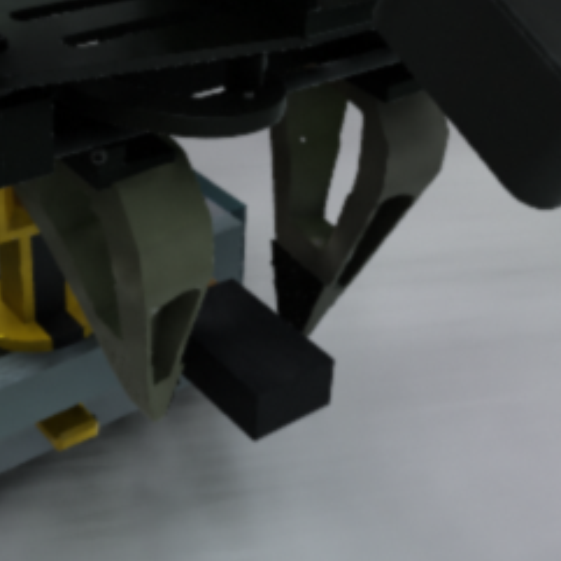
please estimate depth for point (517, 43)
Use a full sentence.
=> The range from the camera to point (517, 43) is 166mm.
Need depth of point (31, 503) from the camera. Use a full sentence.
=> Point (31, 503) is at a depth of 460mm.
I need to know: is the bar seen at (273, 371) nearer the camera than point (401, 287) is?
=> yes
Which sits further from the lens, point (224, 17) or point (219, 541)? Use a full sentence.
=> Of point (219, 541) and point (224, 17), the more remote from the camera is point (219, 541).
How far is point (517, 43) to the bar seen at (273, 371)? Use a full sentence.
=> The actual distance between point (517, 43) and the bar seen at (273, 371) is close to 141mm.
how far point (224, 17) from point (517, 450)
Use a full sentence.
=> The distance separating point (224, 17) and point (517, 450) is roughly 325mm.
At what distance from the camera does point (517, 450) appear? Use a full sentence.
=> Looking through the camera, point (517, 450) is about 499mm away.
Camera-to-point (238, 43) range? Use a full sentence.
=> The depth of point (238, 43) is 214mm.
